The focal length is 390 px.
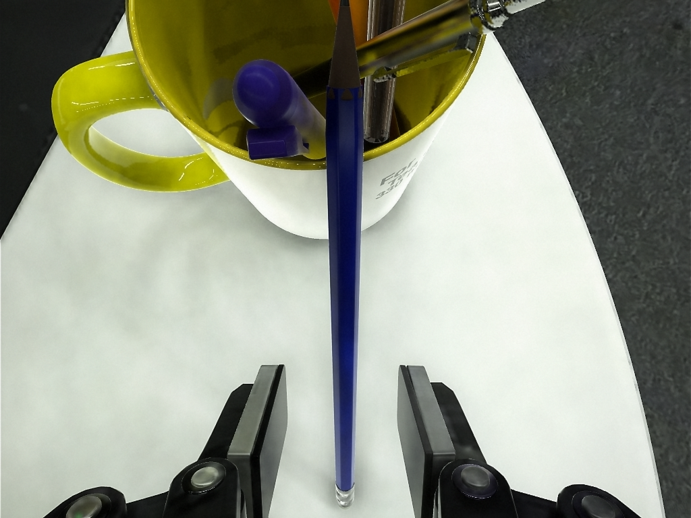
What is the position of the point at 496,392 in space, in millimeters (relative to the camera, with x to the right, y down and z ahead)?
(66, 58, 173)

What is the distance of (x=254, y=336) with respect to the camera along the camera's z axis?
0.578ft

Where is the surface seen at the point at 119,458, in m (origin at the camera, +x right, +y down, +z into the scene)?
(-0.098, 0.087, 0.171)

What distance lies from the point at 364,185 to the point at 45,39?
192 millimetres

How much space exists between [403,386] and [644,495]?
0.478ft

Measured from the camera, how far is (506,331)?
6.92 inches

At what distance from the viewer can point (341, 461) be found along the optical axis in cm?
13.9

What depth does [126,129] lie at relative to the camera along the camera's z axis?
0.19 meters

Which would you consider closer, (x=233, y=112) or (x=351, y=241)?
(x=351, y=241)

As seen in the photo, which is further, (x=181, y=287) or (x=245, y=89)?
(x=181, y=287)

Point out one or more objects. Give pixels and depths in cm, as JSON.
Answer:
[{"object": "blue pencil", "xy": [340, 143], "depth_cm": 7.2}, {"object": "silver pen", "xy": [416, 44], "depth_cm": 9.1}, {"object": "blue pen", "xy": [269, 88], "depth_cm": 4.7}]

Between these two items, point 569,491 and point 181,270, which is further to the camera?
point 181,270

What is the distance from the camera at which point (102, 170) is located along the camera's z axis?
126 millimetres

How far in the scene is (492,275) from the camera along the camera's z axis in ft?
0.59

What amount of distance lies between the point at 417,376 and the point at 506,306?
3.53 inches

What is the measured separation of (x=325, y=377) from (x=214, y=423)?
0.172ft

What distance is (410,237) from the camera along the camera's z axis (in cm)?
18.0

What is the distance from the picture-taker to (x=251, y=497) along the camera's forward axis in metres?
0.08
